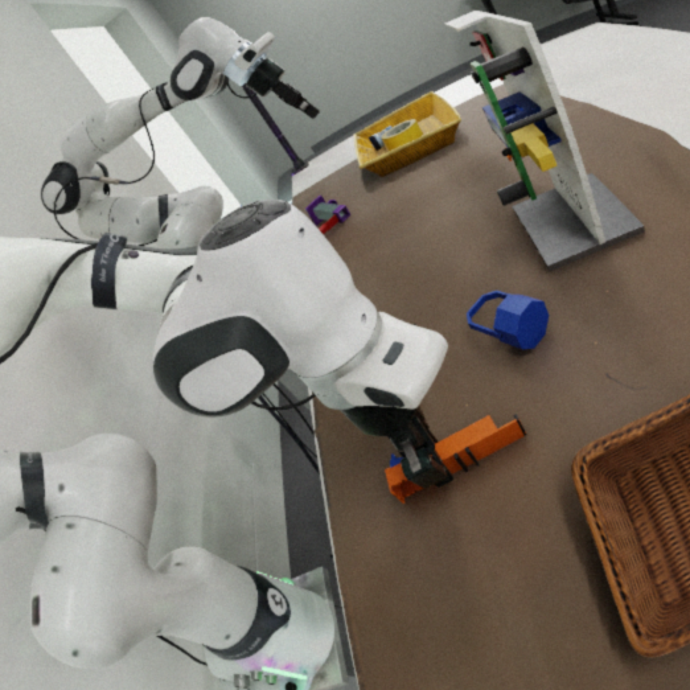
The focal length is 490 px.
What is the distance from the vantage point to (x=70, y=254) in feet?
1.27

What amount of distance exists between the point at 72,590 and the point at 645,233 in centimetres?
81.1

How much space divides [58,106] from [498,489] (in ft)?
6.58

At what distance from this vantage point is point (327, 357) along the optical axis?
14.65 inches

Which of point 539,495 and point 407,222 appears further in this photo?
point 407,222

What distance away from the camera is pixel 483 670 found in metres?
0.36

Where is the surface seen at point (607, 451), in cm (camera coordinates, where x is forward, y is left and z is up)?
(38.0, -23.1, -9.4)

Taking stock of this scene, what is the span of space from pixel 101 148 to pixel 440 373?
2.936 feet

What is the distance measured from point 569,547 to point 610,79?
3.882 ft

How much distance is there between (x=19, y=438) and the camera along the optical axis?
0.85 m

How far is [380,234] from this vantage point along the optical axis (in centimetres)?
101.6

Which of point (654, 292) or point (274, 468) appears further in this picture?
point (274, 468)

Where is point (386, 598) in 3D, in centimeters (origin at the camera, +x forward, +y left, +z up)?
(46.8, -3.9, -26.8)

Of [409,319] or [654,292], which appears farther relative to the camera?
[409,319]

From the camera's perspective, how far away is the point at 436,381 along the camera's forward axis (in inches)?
25.31

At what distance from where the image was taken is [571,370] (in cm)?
52.9

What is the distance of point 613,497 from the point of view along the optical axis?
0.39 meters
